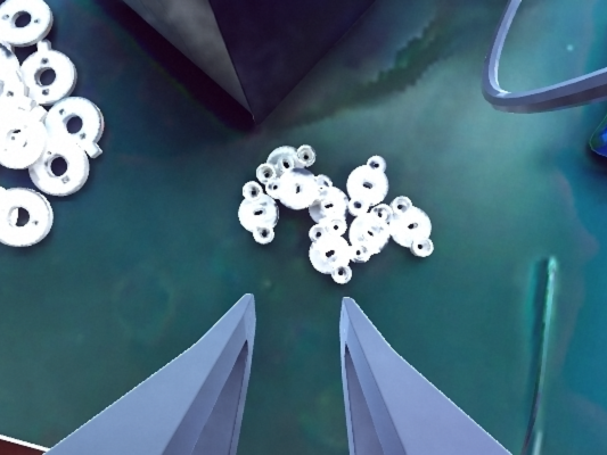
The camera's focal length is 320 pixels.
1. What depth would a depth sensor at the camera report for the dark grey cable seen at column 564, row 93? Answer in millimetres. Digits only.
55
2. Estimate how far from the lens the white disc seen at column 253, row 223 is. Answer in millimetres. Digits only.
146
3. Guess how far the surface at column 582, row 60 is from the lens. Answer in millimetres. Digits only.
153
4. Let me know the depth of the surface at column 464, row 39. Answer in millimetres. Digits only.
155
